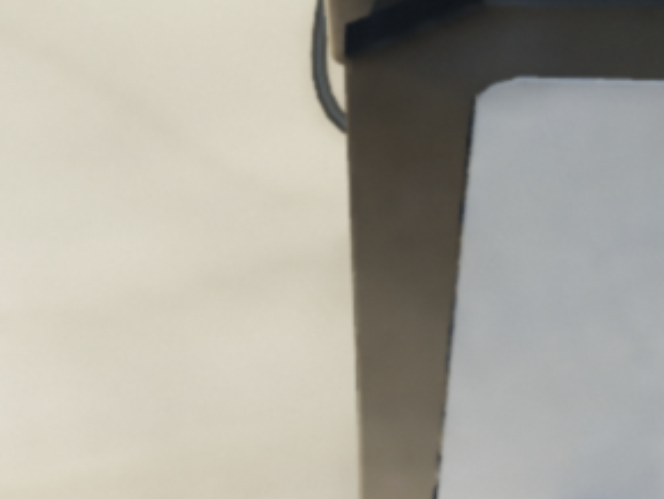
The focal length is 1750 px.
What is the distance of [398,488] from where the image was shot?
204 millimetres

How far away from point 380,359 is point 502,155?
0.04 m

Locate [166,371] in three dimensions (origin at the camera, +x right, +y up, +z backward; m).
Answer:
(-0.026, -0.019, -0.282)

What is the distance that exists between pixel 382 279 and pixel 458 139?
28 mm

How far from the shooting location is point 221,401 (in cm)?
28.0

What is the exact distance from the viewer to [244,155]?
0.29 metres

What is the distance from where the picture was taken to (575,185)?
0.13m

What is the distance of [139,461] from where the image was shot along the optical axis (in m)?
0.28

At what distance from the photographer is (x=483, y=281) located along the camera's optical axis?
0.15m

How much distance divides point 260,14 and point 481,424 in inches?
5.33

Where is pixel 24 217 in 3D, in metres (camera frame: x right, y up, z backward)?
(-0.051, 0.005, -0.290)

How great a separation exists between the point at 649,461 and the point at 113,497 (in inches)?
4.33

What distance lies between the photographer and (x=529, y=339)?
16.1 cm

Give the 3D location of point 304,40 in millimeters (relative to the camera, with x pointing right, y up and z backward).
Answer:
(-5, 36, -299)

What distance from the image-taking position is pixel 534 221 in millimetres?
139

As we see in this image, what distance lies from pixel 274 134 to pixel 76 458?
0.06 m

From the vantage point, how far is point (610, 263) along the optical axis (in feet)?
0.48
